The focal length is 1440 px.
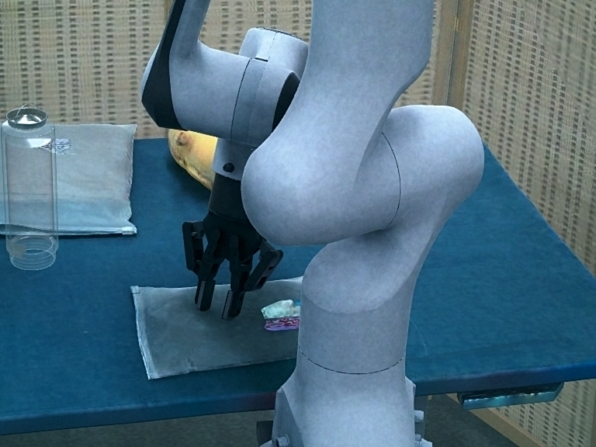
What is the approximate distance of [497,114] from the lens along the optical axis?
254.7 cm

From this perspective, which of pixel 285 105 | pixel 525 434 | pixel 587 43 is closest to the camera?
pixel 285 105

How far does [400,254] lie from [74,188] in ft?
2.523

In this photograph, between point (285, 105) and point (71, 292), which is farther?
point (71, 292)

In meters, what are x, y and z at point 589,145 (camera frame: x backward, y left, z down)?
(-2.336, -0.474, -0.127)

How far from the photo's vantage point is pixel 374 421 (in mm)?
1418

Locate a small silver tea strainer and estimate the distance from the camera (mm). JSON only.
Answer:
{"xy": [27, 119], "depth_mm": 1805}

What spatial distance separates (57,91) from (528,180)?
838mm

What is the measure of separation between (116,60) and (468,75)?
0.632m

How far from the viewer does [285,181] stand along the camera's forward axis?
1283 mm

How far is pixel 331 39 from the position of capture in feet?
4.182

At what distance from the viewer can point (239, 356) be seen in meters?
1.686

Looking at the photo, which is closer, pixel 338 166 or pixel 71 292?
pixel 338 166

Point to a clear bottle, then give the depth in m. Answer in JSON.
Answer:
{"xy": [32, 237], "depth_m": 1.827}

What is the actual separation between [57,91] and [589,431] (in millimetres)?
1119

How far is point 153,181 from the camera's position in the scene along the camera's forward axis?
2103 mm

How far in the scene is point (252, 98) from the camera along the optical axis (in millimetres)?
1567

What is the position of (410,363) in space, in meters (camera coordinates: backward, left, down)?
(-1.708, -0.134, 0.167)

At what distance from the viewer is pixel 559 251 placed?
197.5 centimetres
